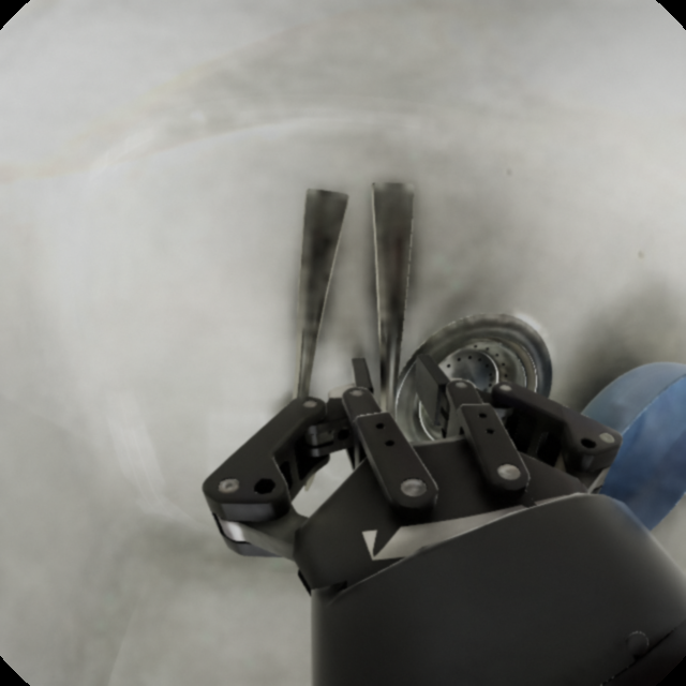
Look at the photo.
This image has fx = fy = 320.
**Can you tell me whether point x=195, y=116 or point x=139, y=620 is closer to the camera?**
Point x=195, y=116

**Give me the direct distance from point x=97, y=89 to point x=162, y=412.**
17.9 cm

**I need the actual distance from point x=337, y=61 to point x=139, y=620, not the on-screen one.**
35.0 cm

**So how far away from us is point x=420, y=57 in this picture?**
8.9 cm

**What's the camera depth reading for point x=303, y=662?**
14.3 cm

